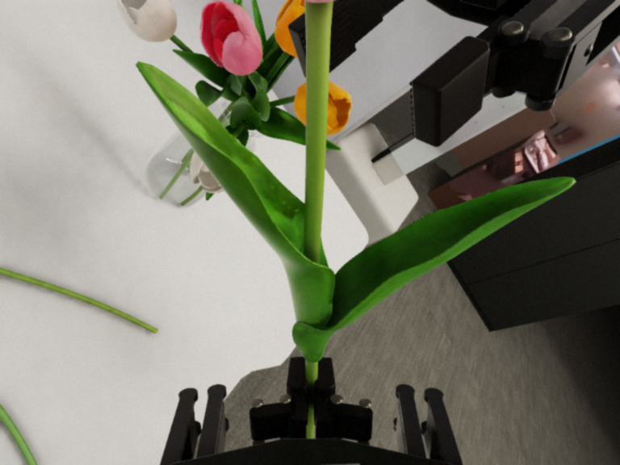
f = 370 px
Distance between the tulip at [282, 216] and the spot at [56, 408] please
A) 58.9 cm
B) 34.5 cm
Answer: B)
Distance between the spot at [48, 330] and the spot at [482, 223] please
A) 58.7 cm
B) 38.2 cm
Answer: B)
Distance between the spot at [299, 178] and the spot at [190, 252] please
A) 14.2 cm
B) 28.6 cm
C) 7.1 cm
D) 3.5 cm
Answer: B)
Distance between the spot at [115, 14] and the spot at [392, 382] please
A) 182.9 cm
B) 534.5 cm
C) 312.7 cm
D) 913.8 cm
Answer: A)
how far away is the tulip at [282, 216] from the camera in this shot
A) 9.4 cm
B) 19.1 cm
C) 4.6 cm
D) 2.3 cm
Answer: A)
